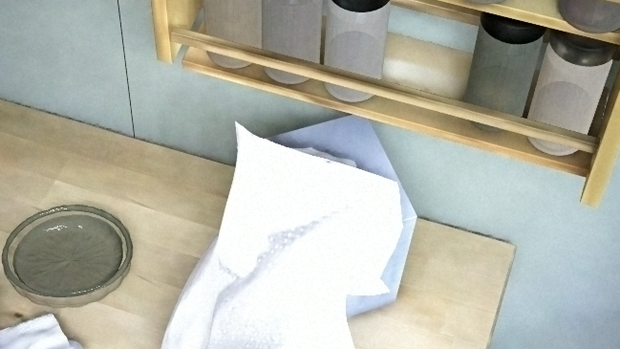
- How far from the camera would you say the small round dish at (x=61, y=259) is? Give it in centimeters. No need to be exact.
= 96
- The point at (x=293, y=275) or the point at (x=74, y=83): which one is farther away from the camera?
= point at (x=74, y=83)
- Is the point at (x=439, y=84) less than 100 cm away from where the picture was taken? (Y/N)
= Y
